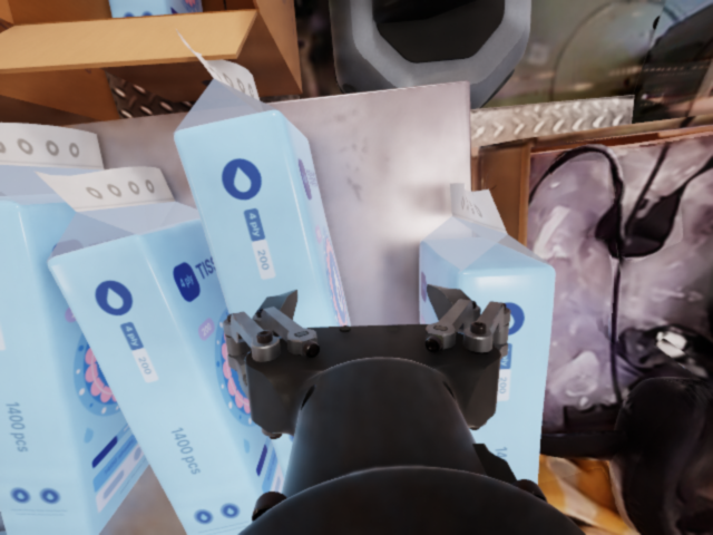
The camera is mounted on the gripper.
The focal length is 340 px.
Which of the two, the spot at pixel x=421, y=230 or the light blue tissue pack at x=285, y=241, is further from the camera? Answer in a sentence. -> The spot at pixel x=421, y=230 is the more distant one.
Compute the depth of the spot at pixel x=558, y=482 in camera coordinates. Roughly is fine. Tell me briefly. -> Maybe 37 cm.
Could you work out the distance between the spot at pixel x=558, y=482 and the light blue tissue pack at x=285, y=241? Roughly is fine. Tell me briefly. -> Around 39 cm.
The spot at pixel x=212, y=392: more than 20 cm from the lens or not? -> Yes
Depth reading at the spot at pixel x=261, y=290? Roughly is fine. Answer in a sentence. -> It's about 27 cm away.
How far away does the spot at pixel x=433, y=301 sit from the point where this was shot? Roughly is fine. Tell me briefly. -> Roughly 21 cm.
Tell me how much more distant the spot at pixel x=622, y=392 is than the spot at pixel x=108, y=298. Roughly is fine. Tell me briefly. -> 12 cm farther.
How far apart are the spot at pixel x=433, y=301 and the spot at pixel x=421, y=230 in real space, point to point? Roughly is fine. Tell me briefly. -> Close to 23 cm.
